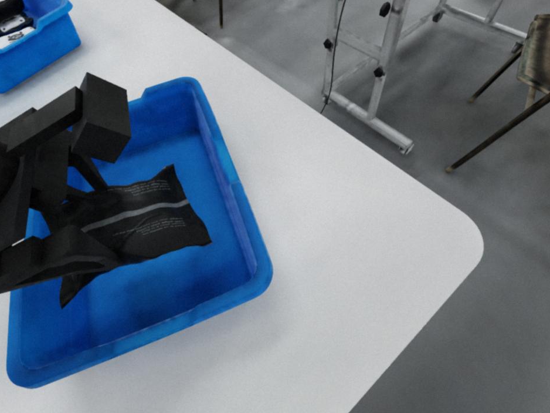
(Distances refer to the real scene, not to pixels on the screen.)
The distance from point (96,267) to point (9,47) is 53.4 centimeters.
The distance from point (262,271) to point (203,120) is 22.3 centimeters.
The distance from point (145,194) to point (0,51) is 49.7 centimeters.
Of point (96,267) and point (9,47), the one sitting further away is point (9,47).
